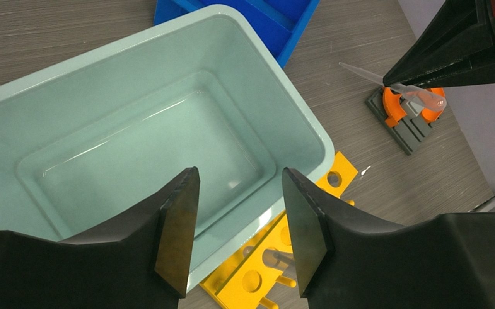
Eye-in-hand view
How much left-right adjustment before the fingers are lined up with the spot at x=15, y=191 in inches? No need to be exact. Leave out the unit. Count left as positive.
+8
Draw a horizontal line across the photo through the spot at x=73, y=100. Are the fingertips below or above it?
Below
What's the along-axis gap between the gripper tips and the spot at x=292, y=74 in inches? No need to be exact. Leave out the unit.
13
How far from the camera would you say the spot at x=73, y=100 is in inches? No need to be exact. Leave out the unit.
11
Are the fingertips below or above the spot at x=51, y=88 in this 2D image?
Below
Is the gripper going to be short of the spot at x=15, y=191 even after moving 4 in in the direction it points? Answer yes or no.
No
